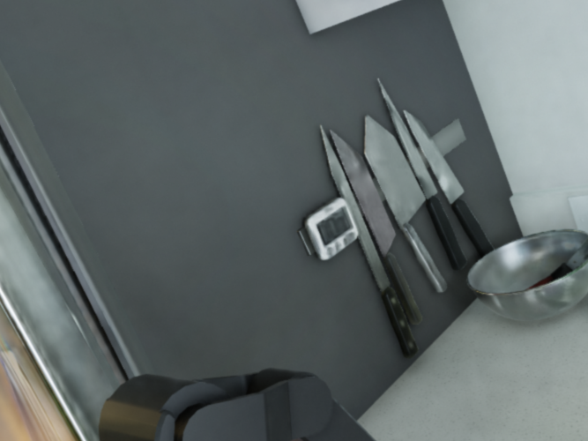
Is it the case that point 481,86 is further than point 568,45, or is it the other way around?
point 481,86

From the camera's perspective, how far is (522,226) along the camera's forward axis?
4.516 feet

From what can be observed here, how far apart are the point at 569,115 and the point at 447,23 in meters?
0.246

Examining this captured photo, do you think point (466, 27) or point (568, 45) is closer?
point (568, 45)

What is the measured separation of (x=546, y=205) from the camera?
4.343 ft

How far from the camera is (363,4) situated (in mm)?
1005

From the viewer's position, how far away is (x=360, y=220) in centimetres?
111.3

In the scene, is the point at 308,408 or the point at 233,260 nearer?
the point at 308,408

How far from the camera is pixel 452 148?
50.03 inches

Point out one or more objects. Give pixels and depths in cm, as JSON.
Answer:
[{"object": "steel bowl", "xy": [521, 257], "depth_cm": 124.9}, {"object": "cleaver", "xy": [387, 160], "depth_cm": 116.1}, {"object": "small knife", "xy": [425, 142], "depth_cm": 122.2}]

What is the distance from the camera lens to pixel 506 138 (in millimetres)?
1344

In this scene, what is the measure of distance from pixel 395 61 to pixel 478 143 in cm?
22.7

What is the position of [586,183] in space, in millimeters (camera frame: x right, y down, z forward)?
(478, -61, 1281)

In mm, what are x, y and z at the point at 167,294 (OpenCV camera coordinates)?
(-146, 85, 910)

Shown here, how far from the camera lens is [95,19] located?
87.9 centimetres

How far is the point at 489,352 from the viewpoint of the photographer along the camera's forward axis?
3.638 ft

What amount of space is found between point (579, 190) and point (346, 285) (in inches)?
17.61

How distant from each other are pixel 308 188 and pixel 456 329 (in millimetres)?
347
